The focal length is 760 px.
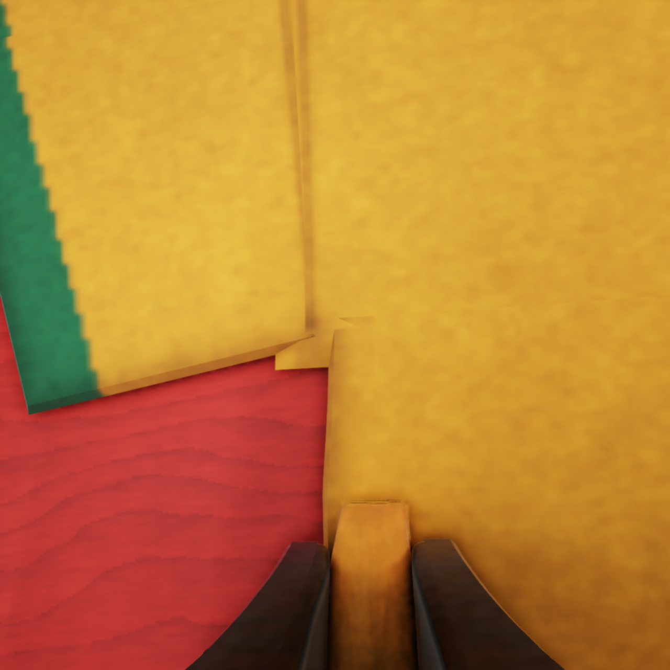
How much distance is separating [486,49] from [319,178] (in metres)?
0.036

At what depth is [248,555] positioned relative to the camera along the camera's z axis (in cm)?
12.7

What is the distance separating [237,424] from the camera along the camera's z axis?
0.431 ft

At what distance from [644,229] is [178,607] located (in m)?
0.098

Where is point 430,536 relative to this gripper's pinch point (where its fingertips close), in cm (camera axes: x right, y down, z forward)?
(0.9, -0.9, 0.1)

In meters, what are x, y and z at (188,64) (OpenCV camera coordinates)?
(-0.027, -0.049, 0.139)

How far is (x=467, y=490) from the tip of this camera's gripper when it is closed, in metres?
0.022

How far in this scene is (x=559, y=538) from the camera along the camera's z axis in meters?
0.116

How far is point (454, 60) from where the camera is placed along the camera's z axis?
0.132 metres

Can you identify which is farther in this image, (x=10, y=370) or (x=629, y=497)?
(x=10, y=370)

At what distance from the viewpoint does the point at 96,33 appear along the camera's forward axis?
0.469ft

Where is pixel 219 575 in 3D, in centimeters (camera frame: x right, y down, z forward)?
(-1.9, 4.0, 12.7)

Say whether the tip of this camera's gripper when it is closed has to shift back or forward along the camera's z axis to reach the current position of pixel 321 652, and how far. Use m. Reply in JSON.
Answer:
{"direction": "back", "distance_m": 0.018}

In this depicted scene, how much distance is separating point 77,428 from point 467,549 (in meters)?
0.070

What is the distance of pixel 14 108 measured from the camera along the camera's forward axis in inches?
5.62

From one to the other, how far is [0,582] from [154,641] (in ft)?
0.097

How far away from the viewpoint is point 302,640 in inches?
3.40

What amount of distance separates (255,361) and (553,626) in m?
0.063

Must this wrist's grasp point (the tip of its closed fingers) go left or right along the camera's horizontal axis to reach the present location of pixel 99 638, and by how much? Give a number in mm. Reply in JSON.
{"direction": "left", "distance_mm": 46}

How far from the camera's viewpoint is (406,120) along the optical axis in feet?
0.431

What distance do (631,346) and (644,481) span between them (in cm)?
2.1

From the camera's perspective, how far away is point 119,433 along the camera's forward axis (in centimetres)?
13.4

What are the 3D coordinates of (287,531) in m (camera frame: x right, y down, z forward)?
(-0.008, 0.033, 0.127)
